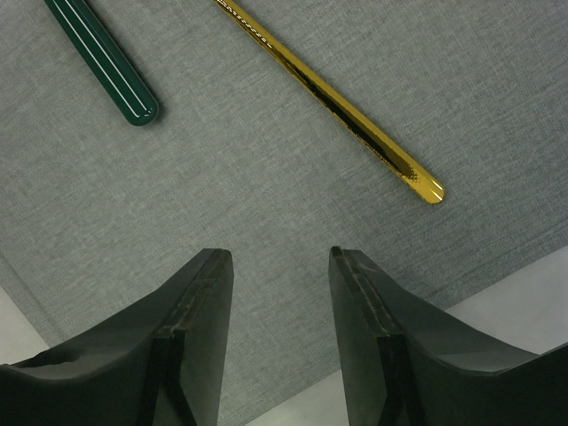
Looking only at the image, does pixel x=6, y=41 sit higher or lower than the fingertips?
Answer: Pixel x=6, y=41 is higher in the image.
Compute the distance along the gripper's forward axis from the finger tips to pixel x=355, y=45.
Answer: Something like 101 mm.
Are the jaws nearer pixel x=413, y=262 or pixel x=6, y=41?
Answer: Looks like pixel x=413, y=262.
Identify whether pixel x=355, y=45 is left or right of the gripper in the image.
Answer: It's right for pixel x=355, y=45.
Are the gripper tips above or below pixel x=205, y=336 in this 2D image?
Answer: The gripper tips appear above pixel x=205, y=336 in the 2D image.
